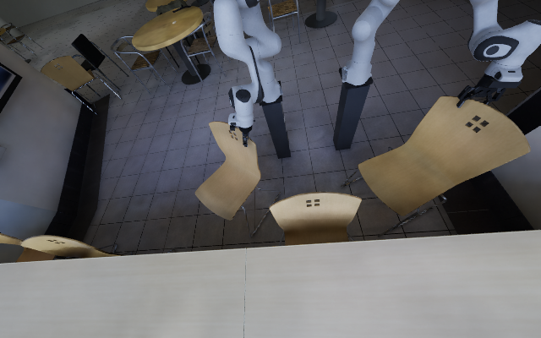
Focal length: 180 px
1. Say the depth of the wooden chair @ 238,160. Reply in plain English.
Roughly 1.40 meters.
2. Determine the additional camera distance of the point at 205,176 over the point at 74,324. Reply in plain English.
Around 1.17 meters deeper.
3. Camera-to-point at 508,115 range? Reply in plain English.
Depth: 1.35 meters.
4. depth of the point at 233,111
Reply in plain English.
Maybe 2.44 meters.
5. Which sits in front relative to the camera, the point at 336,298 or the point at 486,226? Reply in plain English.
Should be the point at 336,298.
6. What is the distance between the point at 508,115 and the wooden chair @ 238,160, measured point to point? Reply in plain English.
roughly 2.09 meters
